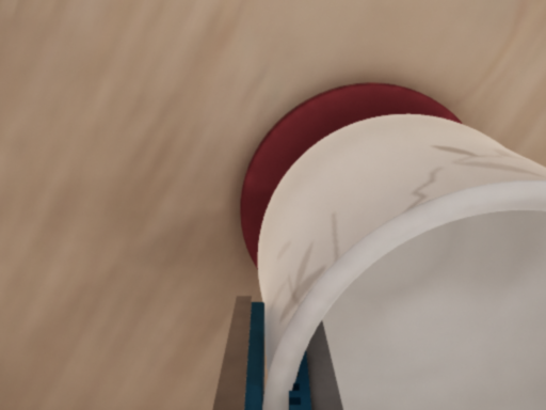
Point (448, 409) from point (103, 372), distance? In centimetres, please.
=> about 13.9cm
Distance of point (307, 366) from the lens? In centimetres, please.
=> about 11.5cm
how about point (448, 409), is it farther than 10cm from the camera
Return a boolean.
=> true
30cm — is point (60, 282) closer than that to the camera? Return a boolean.
=> true
How far does the camera sit from point (185, 322)? In centimetres, please.
=> about 23.8cm
What is the Euclidean distance between point (185, 322) and point (60, 282)? In centimetres, please.
=> about 5.1cm
Distance from camera: which is greater, point (48, 65) or point (39, 340)?
=> point (39, 340)
